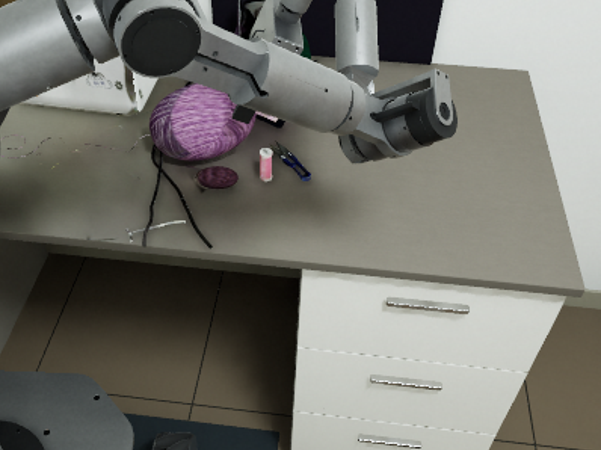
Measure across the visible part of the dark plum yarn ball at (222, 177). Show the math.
True size: about 7.2 cm
Edge pixels: (194, 177), (238, 177)
Size in the image = 238 - 194 = 44 px
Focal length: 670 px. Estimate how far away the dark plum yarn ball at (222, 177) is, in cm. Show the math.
Depth = focal length * true size / size in the image = 670 * 7.2 / 44 = 109.6 cm
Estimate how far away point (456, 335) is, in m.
1.118
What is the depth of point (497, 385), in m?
1.206
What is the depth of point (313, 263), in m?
1.011
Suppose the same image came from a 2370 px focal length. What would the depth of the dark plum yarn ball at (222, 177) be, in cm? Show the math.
Depth = focal length * true size / size in the image = 2370 * 7.2 / 44 = 387.8 cm
